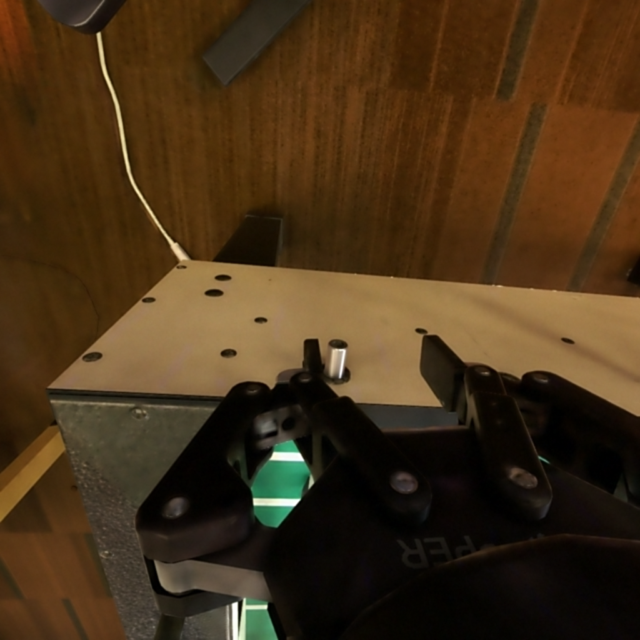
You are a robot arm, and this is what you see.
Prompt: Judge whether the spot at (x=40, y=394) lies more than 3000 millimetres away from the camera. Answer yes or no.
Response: No.

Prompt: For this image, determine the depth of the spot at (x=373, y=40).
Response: Estimated at 829 millimetres.

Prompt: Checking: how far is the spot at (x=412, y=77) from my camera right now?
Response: Approximately 868 millimetres.

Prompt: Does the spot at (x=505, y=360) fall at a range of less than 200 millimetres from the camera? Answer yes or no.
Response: No.

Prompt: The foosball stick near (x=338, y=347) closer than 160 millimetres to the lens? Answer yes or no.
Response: No.

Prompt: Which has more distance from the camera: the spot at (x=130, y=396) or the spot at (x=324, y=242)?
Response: The farther one is the spot at (x=324, y=242).

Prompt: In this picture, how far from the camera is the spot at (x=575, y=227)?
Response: Looks like 1069 millimetres.

